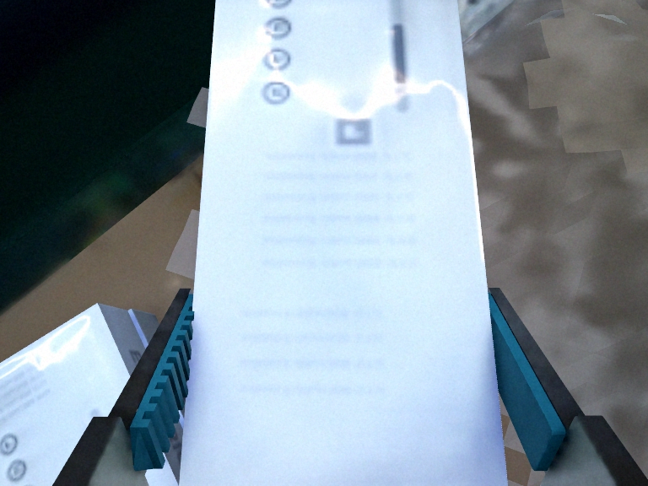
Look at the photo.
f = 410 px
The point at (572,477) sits 8.6 cm from the camera.
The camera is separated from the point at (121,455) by 8.5 cm.
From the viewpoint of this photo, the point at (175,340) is 11.1 cm away.
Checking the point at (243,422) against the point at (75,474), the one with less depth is the point at (75,474).
